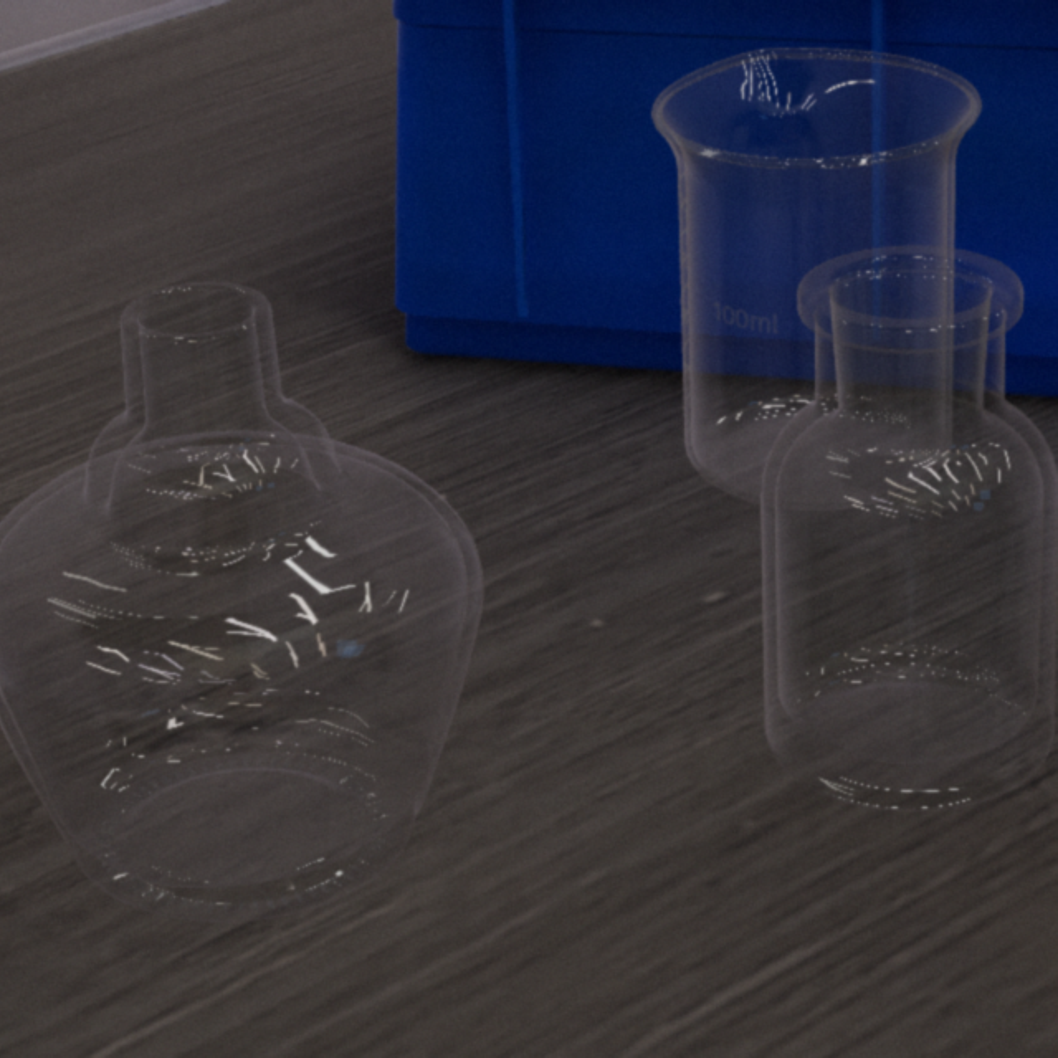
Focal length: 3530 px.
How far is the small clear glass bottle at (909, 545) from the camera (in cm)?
53.7
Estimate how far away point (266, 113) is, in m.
0.852
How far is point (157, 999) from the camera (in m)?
0.515
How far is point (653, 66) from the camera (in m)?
0.669
